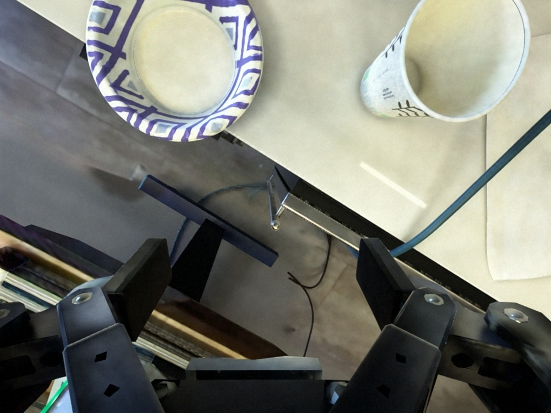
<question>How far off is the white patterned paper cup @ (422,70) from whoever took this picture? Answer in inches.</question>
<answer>11.0 inches</answer>
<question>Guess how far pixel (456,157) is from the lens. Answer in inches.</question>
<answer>12.4 inches</answer>
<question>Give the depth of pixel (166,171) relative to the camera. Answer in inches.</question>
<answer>45.0 inches</answer>
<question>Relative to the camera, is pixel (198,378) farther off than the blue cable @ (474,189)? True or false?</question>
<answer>False</answer>
